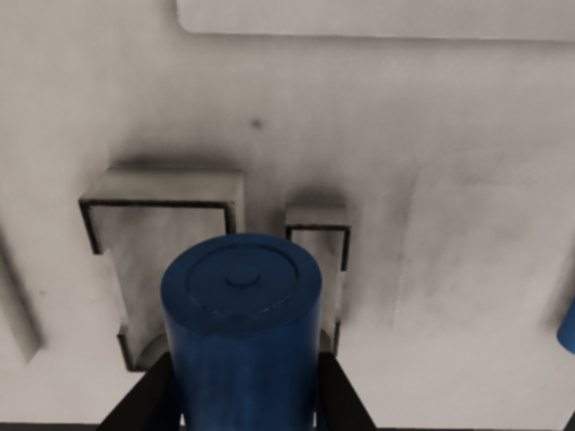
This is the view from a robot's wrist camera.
Compute the depth of the spot at (478, 258) in camera coordinates. Report lengths in millimeters.
136 millimetres

Please report the distance between the lens and the large blue cylinder seen at (235, 347). Report lengths in millimeters.
69 millimetres

For the spot at (423, 213) and the spot at (510, 372), whose distance to the camera is larger?
the spot at (510, 372)

What's the range from the camera to the spot at (69, 273)? Report lengths in millimeters.
141 millimetres

Is it the case that the spot at (541, 296) is closer to the camera than the spot at (89, 165)?
no

Give me the depth of the spot at (556, 315). Report lengths in millimeters.
149 millimetres

